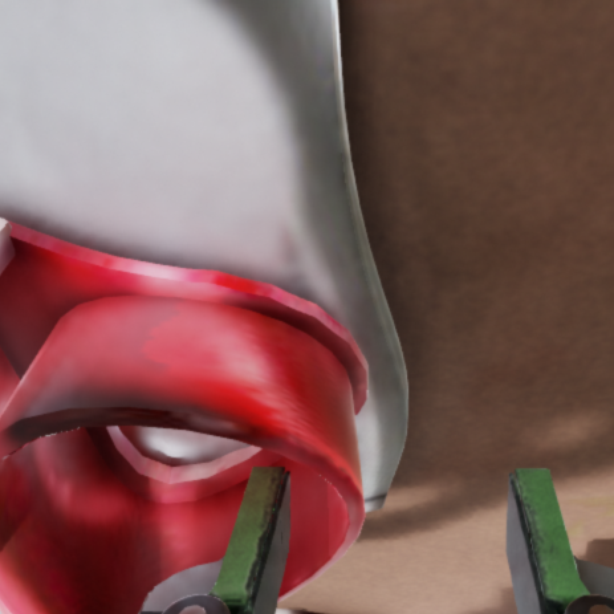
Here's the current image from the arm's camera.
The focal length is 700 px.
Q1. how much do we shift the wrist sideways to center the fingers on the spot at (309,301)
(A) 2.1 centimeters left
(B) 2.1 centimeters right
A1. (A)

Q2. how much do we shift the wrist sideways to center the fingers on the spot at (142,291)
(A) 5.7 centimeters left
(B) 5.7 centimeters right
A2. (A)

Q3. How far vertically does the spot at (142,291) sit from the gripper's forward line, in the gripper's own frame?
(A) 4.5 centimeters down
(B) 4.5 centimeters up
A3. (B)

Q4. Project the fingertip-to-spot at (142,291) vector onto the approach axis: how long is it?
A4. 1.5 centimeters

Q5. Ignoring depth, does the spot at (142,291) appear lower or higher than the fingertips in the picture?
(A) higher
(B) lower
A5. (A)

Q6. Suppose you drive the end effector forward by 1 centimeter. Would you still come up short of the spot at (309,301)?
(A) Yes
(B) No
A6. (A)

